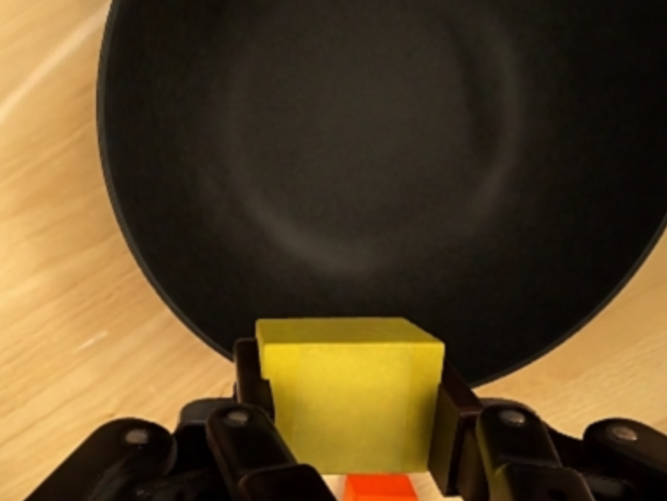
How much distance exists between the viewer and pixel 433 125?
0.249 metres

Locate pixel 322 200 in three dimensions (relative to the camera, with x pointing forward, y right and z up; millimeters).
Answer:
(250, -5, 19)

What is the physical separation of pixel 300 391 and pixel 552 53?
16.0 cm

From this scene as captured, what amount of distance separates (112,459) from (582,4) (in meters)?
0.200

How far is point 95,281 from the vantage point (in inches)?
9.71

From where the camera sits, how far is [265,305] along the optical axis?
227 millimetres

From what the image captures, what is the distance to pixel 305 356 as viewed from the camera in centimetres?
13.5

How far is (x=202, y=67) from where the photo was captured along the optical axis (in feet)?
0.730

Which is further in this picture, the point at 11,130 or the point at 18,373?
the point at 18,373

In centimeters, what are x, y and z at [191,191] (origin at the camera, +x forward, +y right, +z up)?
(22.4, -5.0, 2.1)

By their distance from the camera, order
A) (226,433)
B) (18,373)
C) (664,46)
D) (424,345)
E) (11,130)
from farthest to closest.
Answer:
1. (18,373)
2. (11,130)
3. (664,46)
4. (424,345)
5. (226,433)

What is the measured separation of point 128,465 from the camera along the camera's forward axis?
3.75 inches

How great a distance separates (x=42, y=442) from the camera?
0.259 m

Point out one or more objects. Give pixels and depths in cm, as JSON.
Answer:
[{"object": "yellow cube block", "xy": [335, 419], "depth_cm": 14.0}]

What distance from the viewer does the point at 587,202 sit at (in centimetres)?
23.0

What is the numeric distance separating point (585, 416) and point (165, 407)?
0.187m

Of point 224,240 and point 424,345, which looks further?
point 224,240

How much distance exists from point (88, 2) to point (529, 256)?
0.179 m
